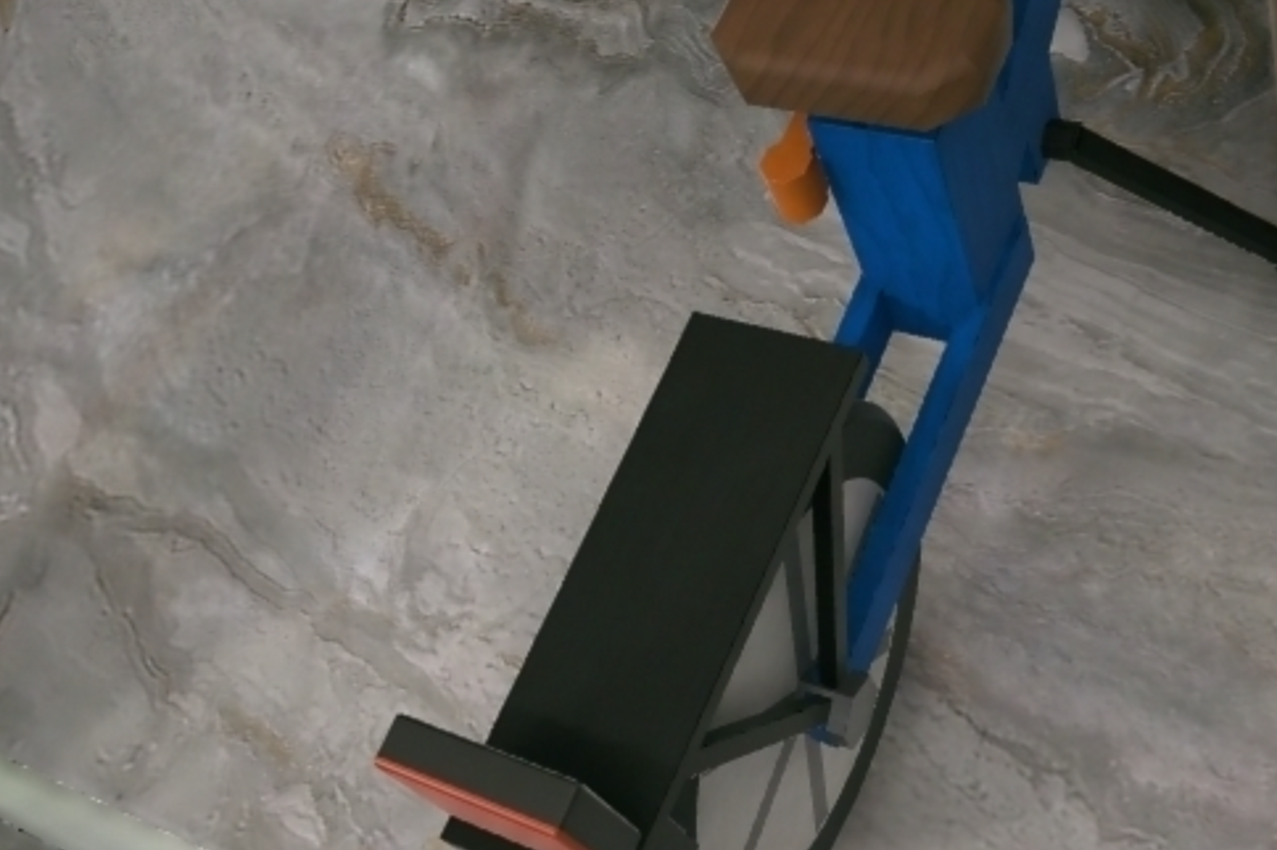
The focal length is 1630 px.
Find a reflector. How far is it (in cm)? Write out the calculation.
Location: (563, 832)
Opposite edges: (382, 743), (635, 848)
Size in the image = √((635 - 382)² + (848 - 743)²) = 274 px
Real size ≈ 4.2 cm
Distance = focal length · real size / size in the image = 1630 · 4.2 / 274 = 25.0 cm
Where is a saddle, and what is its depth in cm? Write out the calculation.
Location: (821, 9)
Opposite edges: (717, 17), (1012, 17)
Size in the image = 1012 - 717 = 295 px
Real size ≈ 5.0 cm
Distance = focal length · real size / size in the image = 1630 · 5.0 / 295 = 27.6 cm
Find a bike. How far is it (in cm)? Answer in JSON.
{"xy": [782, 671], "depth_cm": 31.5}
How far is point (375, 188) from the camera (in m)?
0.518
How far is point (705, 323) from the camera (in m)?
0.293
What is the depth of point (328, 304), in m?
0.504
